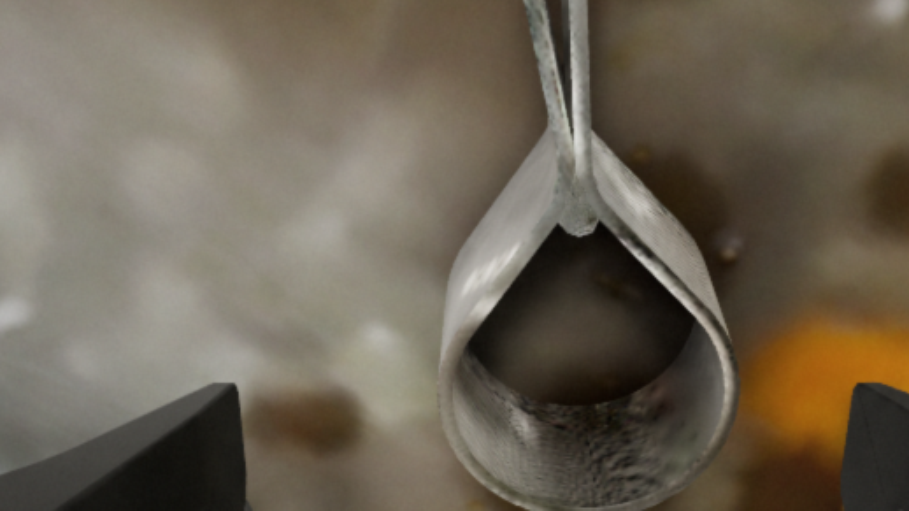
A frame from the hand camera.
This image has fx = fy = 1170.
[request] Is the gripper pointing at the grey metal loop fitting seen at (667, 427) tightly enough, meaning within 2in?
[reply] Yep.
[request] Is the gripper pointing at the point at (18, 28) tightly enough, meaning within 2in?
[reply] Nope.
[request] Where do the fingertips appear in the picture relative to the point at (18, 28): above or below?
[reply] Below.
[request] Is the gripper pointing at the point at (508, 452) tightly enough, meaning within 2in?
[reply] Yep.
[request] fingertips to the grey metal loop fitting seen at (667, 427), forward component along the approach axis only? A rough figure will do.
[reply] 3cm.
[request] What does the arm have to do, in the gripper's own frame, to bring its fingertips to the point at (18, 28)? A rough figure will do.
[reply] Left: 7cm, then up: 4cm, then forward: 4cm.
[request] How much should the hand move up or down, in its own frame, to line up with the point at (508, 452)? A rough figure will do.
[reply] Down: 2cm.
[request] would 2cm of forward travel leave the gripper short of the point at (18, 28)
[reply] Yep.
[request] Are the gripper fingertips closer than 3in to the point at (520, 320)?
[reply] Yep.
